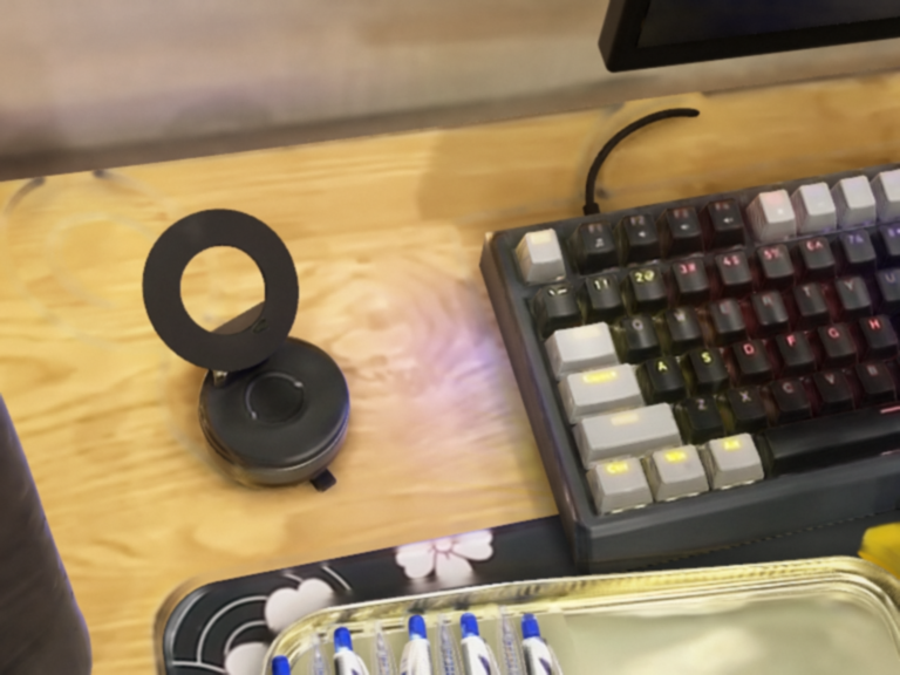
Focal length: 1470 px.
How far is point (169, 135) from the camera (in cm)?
71.4
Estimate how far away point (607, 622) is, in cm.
56.9
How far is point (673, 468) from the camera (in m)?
0.58
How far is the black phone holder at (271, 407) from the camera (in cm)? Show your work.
Physical span: about 11.5 cm
Edges: (188, 215), (306, 482)
Span in pixels = sqrt((306 - 188)^2 + (482 - 215)^2) = 292 px
Depth = focal length * physical span / span in pixels = 1470 * 11.5 / 292 = 57.9 cm
